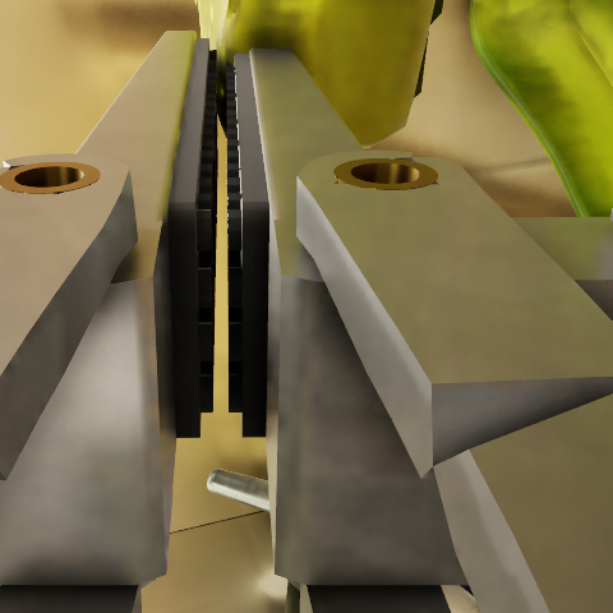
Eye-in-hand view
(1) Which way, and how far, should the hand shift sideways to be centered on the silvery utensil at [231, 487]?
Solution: Close to 0.1 in to the right.
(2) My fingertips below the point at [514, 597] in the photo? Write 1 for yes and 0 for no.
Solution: 0.
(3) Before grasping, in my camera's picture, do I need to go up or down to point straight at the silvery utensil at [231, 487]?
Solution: Looks like down.
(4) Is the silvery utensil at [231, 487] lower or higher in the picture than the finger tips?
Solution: The silvery utensil at [231, 487] is lower in the picture.
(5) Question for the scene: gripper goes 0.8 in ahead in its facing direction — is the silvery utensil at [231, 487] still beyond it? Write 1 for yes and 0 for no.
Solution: 1
